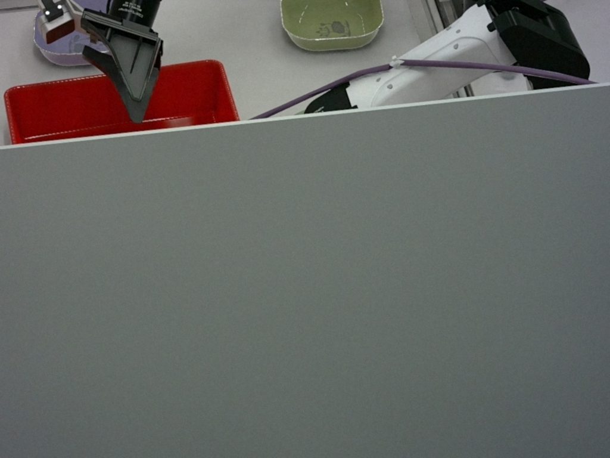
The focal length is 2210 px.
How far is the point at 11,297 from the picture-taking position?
212.1 cm

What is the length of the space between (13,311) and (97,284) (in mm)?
86

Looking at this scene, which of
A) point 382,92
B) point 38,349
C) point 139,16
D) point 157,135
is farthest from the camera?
point 139,16

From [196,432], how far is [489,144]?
44.1cm

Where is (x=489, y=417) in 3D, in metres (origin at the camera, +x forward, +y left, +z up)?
(2.300, -0.192, -0.195)

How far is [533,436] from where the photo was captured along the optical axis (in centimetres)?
232.5

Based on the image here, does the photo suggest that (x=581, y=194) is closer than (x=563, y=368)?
Yes

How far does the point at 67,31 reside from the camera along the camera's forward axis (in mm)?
2782

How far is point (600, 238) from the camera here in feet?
7.125

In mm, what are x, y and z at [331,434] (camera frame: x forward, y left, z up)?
(2285, -27, -212)

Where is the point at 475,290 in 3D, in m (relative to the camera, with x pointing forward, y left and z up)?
(2.191, -0.168, -0.060)

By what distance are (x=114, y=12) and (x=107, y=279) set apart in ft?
2.301

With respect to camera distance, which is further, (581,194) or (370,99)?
(370,99)

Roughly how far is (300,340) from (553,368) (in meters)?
0.270

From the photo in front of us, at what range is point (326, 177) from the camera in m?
2.082

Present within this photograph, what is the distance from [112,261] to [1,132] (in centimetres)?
90.5

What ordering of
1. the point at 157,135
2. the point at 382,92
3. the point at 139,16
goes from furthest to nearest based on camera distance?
1. the point at 139,16
2. the point at 382,92
3. the point at 157,135

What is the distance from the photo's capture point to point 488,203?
83.71 inches

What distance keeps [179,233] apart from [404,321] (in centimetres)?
25.8

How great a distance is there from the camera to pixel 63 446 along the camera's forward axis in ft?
7.369

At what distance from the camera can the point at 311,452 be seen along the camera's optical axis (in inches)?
90.44

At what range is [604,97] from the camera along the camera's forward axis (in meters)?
2.067

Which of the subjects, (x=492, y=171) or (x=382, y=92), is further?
(x=382, y=92)
